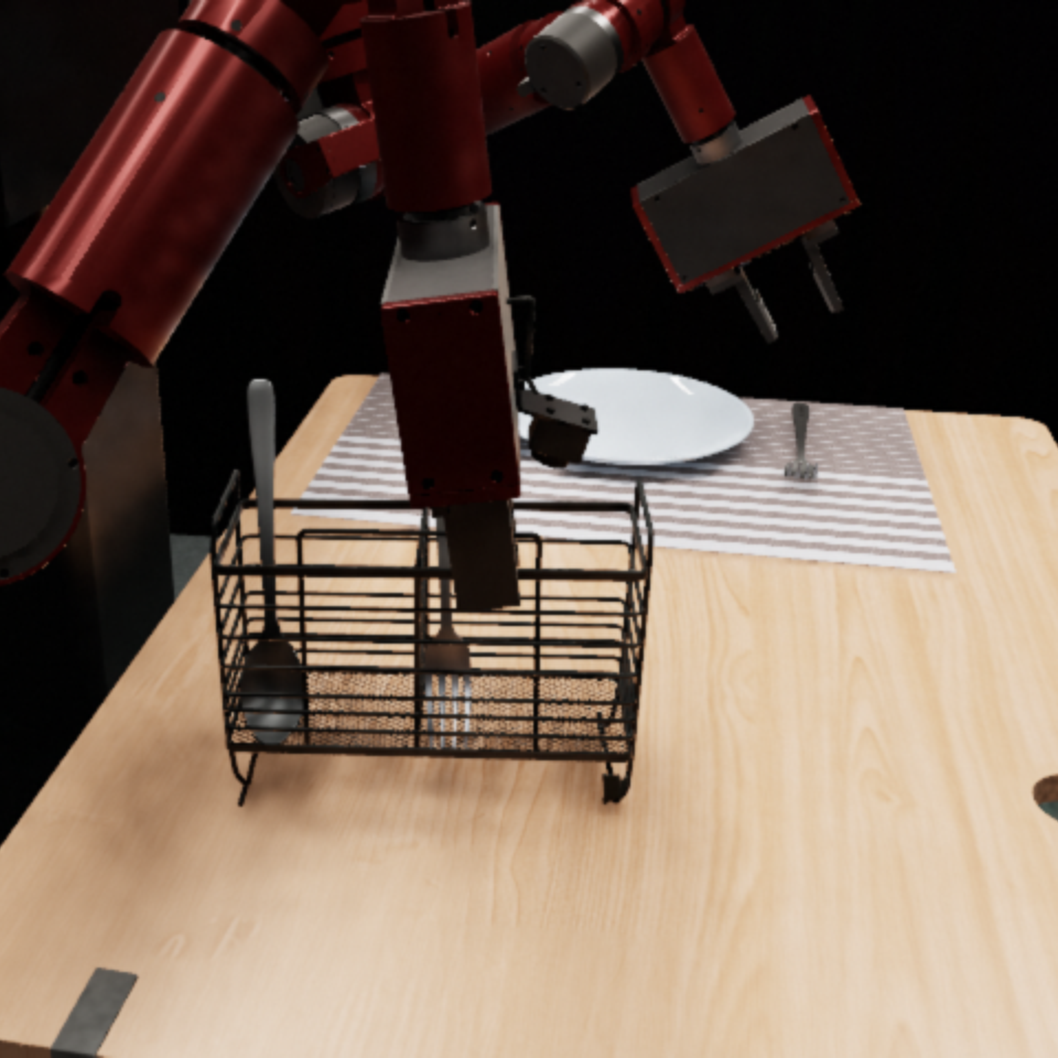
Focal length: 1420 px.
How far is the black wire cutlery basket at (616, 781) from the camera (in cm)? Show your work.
Real size ≈ 20.6 cm
Opposite edges: (216, 637), (643, 649)
Apparent size = √((643 − 216)² + (649 − 637)²) = 427 px
Depth = focal length × real size / apparent size = 1420 × 20.6 / 427 = 68.5 cm
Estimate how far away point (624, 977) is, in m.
0.598
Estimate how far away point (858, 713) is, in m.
0.778
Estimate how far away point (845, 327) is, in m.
2.166
